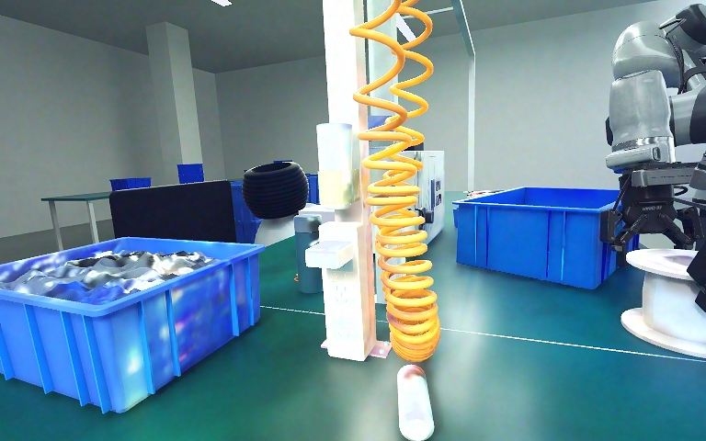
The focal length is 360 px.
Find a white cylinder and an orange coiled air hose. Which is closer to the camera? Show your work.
White cylinder: pixel (413, 390), depth ≈ 40.1 cm
Orange coiled air hose: pixel (405, 295), depth ≈ 46.2 cm
Compare the depths: 40.1 < 46.2
Closer to the camera: white cylinder
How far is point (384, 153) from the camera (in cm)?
44.4
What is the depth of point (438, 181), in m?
1.273
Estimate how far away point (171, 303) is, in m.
0.479
